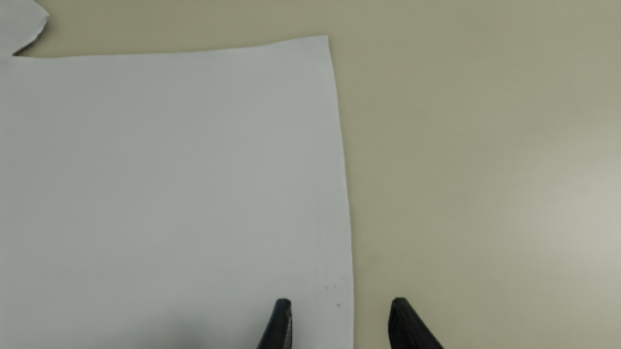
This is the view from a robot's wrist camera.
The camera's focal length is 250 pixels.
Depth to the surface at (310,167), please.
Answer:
21.5 centimeters
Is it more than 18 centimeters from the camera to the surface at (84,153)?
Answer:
yes
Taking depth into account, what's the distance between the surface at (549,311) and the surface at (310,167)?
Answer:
19.1 centimeters
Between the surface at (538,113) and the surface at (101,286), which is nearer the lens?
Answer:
the surface at (101,286)
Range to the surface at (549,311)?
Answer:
16.4 centimeters
